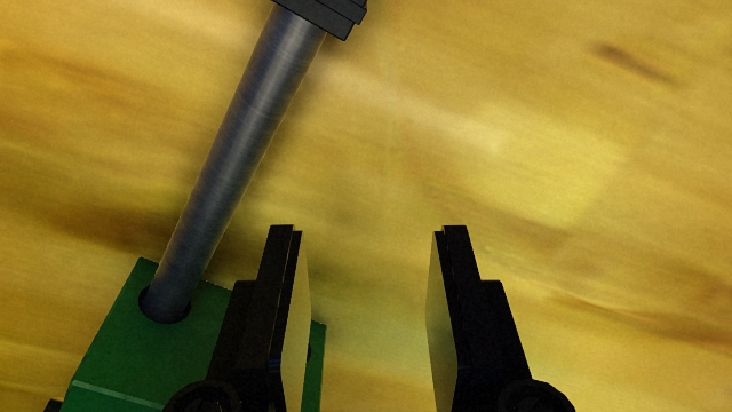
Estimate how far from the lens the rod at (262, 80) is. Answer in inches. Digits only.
4.7
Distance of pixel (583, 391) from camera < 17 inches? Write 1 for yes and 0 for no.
1
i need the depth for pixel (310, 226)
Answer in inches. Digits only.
6.9
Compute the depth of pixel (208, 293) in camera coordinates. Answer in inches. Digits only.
7.3
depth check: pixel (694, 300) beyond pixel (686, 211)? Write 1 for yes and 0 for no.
1
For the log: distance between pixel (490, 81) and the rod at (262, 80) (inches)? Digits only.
2.6
